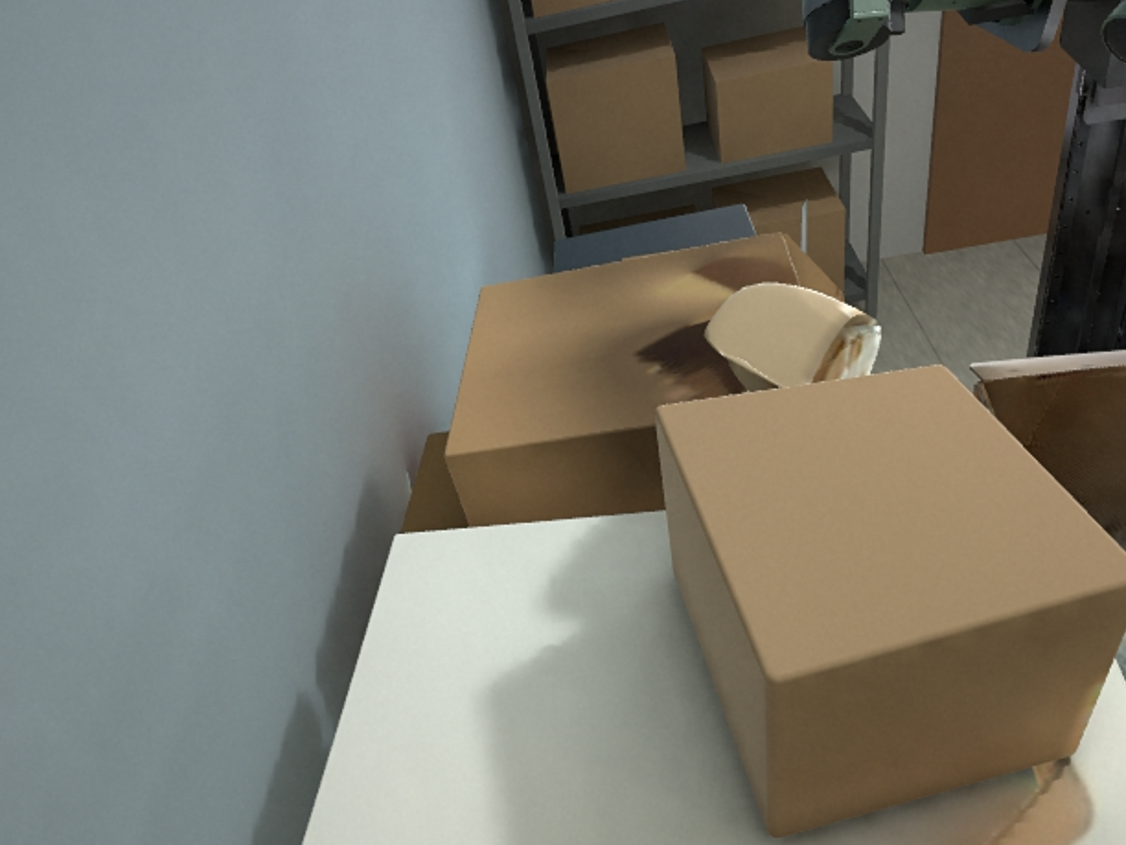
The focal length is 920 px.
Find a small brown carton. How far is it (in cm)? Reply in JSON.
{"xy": [926, 536], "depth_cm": 38.0}
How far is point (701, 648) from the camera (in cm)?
50.9
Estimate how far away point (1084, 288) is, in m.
1.45
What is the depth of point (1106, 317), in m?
1.48
